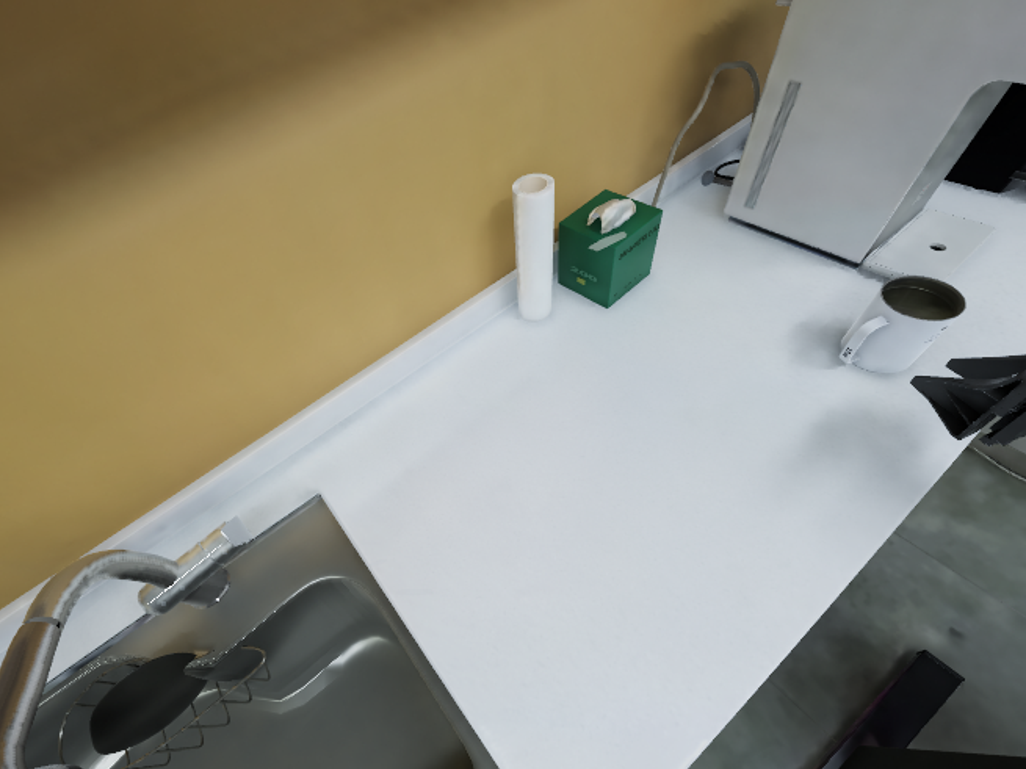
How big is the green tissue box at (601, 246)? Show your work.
Real span ≈ 17.2 cm
Edge pixels: (559, 231), (651, 265)
Span in pixels = √((651 − 559)² + (265 − 231)²) = 98 px
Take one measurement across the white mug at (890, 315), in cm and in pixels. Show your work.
Real span ≈ 9.3 cm
Edge pixels: (872, 297), (925, 350)
Span in pixels = √((925 − 872)² + (350 − 297)²) = 75 px
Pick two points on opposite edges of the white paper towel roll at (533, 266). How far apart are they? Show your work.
Real span ≈ 22.2 cm
Edge pixels: (533, 173), (533, 322)
Span in pixels = 322 − 173 = 149 px
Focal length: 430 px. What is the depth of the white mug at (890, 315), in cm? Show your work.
Distance = focal length × real span ÷ span in pixels = 430 × 9.3 ÷ 75 = 53.3 cm
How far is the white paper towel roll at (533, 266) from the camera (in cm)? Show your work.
Distance = focal length × real span ÷ span in pixels = 430 × 22.2 ÷ 149 = 64.1 cm
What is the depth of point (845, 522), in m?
0.50
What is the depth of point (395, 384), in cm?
72.4
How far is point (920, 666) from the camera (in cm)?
104.2
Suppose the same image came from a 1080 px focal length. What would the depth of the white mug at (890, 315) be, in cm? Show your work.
Distance = focal length × real span ÷ span in pixels = 1080 × 9.3 ÷ 75 = 133.9 cm
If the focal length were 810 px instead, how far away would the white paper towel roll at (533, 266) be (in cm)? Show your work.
Distance = focal length × real span ÷ span in pixels = 810 × 22.2 ÷ 149 = 120.7 cm
